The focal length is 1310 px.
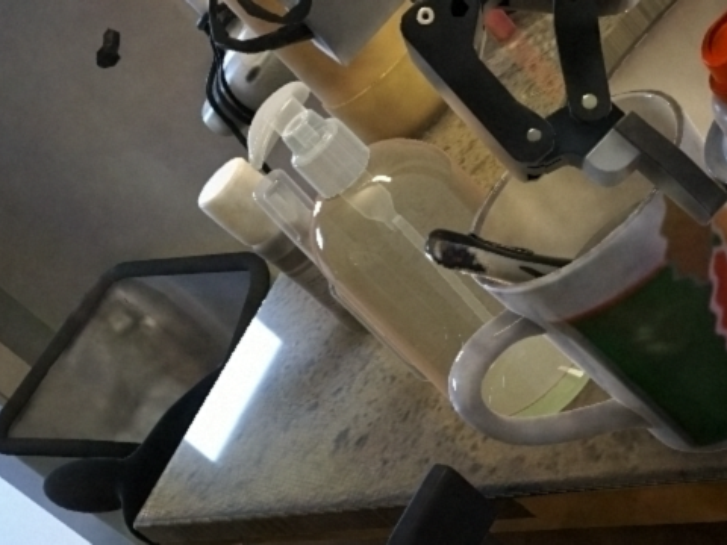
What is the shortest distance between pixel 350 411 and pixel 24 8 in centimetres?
91.1

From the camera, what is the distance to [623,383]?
45.7cm

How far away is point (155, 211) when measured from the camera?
166.3cm

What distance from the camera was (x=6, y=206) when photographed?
182.3cm

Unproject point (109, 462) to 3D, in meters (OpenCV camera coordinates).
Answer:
(-0.275, 0.206, 1.424)

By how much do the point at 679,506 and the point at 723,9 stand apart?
1.330 ft

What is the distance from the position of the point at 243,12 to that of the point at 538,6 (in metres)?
0.482

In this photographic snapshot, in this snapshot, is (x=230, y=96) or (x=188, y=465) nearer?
(x=188, y=465)

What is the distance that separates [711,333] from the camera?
1.430 feet

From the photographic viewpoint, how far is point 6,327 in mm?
2036

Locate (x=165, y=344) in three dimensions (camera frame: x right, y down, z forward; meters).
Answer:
(-0.272, 0.099, 1.801)

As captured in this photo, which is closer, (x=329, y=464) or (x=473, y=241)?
(x=473, y=241)

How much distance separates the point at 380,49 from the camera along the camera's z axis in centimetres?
85.0

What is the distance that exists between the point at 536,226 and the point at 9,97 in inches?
48.12

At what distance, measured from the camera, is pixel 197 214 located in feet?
5.332

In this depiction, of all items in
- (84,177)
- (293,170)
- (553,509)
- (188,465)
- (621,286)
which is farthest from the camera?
(84,177)

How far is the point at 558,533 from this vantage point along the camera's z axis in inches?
24.19

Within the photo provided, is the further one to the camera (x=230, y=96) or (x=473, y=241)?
(x=230, y=96)

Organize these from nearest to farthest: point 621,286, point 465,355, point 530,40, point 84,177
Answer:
point 621,286 < point 465,355 < point 530,40 < point 84,177

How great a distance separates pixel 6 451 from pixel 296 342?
36.14 inches

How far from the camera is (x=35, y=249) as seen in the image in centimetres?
188.8

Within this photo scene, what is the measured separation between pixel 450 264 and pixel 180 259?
1201 mm

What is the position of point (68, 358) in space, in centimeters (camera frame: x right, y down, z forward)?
(-38.6, 11.2, 172.4)
